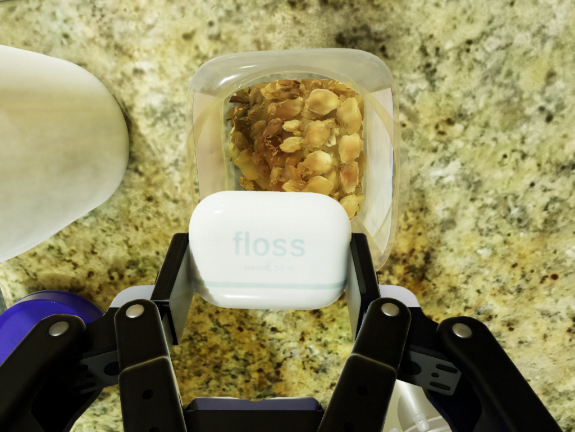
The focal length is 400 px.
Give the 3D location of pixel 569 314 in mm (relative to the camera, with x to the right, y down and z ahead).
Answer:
(270, 94, 382)

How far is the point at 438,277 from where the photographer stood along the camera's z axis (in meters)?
0.37

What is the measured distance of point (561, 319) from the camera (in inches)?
15.09

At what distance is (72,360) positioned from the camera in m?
0.11

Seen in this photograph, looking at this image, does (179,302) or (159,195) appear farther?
(159,195)

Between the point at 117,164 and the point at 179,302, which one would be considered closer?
the point at 179,302

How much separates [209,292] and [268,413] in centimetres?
6.1

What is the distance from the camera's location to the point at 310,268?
0.14 meters

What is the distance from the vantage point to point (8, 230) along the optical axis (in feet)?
0.70

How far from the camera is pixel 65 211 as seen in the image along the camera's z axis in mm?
269

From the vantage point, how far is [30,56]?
26.3 centimetres

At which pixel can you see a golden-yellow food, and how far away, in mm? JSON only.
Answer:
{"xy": [317, 158], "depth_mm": 296}

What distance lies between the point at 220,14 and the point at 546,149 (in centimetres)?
29.6

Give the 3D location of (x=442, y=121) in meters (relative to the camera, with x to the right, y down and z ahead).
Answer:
(0.132, -0.080, 0.339)

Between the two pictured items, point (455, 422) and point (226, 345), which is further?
point (226, 345)

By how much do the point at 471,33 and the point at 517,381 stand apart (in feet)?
1.01

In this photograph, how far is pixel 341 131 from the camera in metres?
0.30

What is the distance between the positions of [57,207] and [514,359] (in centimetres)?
42.2
